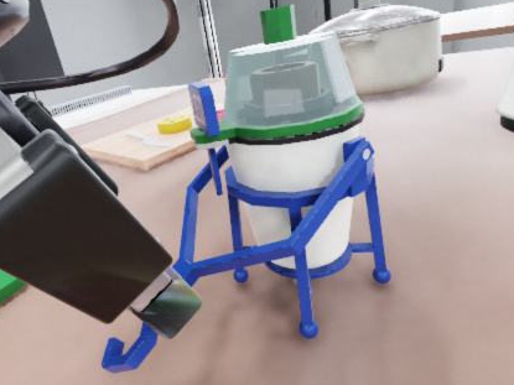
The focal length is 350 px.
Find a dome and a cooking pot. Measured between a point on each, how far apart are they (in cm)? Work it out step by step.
Dome: pixel (296, 90), depth ≈ 16.4 cm
Cooking pot: pixel (356, 22), depth ≈ 65.0 cm
Offset across the image ≈ 32.3 cm
Depth offset = 65.0 − 16.4 = 48.6 cm
Distance = √(offset across the image² + depth offset²) = √(32.3² + 48.6²) = 58.4 cm
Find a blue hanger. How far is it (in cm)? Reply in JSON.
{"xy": [344, 181], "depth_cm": 16.1}
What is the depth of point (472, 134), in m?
0.427
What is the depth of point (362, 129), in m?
0.522
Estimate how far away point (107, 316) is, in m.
0.101
